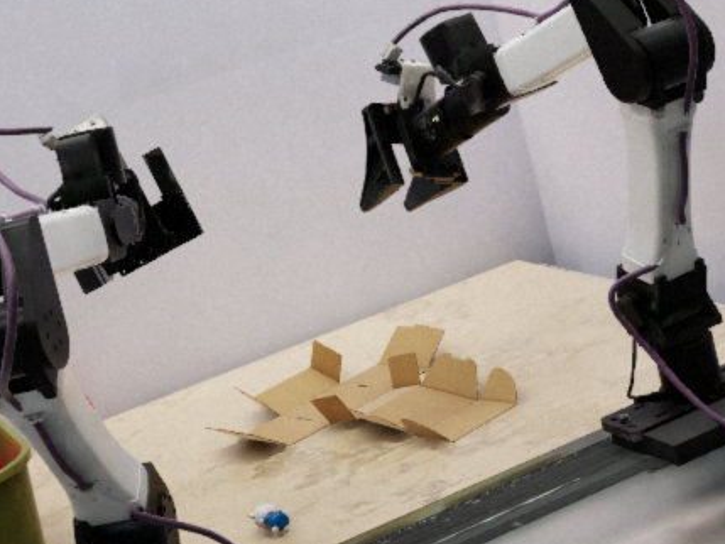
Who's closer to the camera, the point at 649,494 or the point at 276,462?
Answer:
The point at 649,494 is closer to the camera.
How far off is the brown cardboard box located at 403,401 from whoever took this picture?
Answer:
The brown cardboard box located at 403,401 sits about 2.0 m away.
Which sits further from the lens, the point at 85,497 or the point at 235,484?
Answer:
The point at 235,484.
